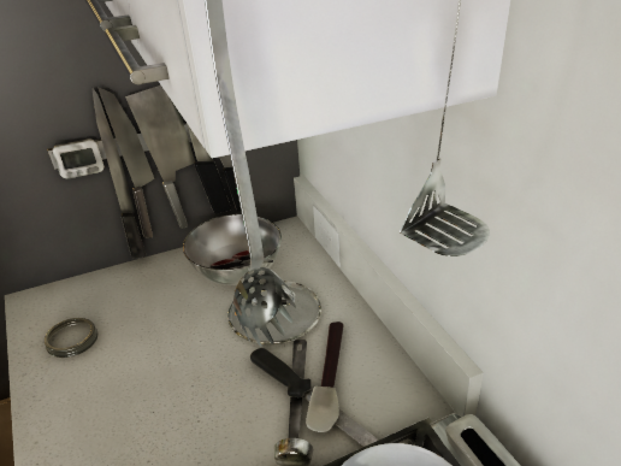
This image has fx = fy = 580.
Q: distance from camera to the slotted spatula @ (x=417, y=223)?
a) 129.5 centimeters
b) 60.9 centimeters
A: b
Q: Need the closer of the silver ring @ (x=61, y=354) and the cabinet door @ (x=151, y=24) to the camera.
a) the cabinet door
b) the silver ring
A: a
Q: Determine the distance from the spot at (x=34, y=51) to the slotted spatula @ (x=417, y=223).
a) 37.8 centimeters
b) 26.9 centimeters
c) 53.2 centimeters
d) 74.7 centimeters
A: d
